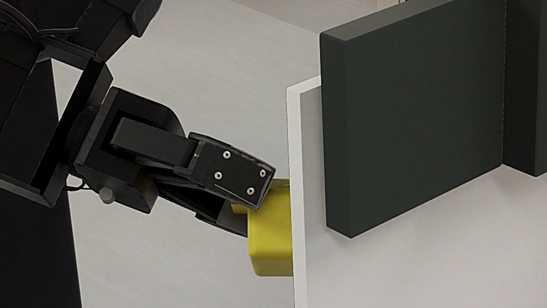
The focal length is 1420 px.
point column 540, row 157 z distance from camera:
43.5 centimeters
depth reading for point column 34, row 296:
147.5 centimeters
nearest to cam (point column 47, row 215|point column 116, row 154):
point column 116, row 154
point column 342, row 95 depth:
38.9 centimeters
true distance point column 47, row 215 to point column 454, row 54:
108.3 centimeters
